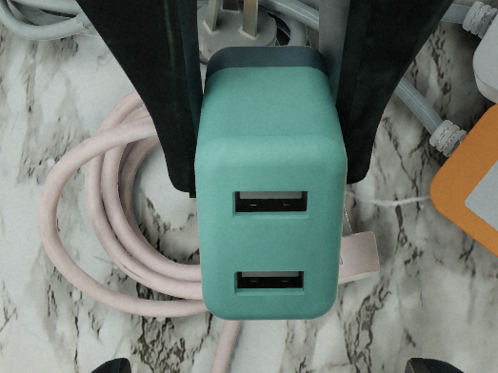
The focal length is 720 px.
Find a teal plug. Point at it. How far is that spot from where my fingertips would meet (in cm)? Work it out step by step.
Where the fingertips would meet: at (275, 355), depth ~ 11.6 cm
Teal plug: at (295, 179), depth ~ 12.3 cm
Ahead = object depth - fingertip depth = 12.3 - 11.6 = 0.7 cm
Right of the fingertips ~ 0.4 cm
Down from the fingertips ~ -2.8 cm
Distance = sqrt(ahead**2 + right**2 + down**2) = sqrt(0.7**2 + 0.4**2 + (-2.8)**2) = 2.9 cm
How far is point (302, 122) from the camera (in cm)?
12.7
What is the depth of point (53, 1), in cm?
33.9
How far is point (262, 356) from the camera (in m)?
0.318
